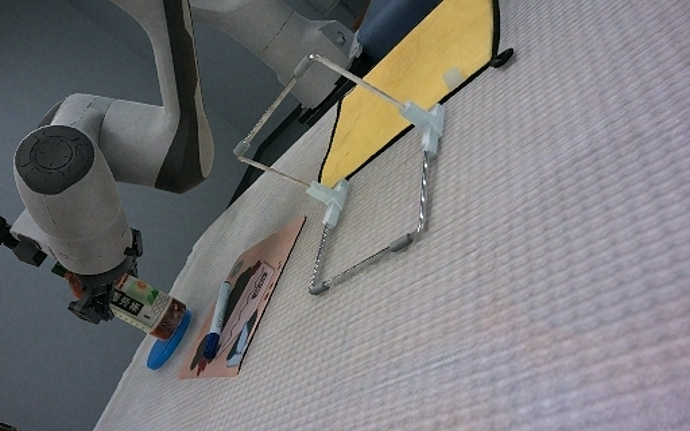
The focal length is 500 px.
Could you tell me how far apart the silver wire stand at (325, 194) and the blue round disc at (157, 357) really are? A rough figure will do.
16 in
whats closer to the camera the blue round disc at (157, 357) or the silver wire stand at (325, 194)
The silver wire stand
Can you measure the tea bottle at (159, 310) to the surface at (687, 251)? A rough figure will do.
27 in
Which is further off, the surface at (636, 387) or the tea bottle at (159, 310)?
The tea bottle at (159, 310)
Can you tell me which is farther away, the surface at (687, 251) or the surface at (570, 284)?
The surface at (570, 284)
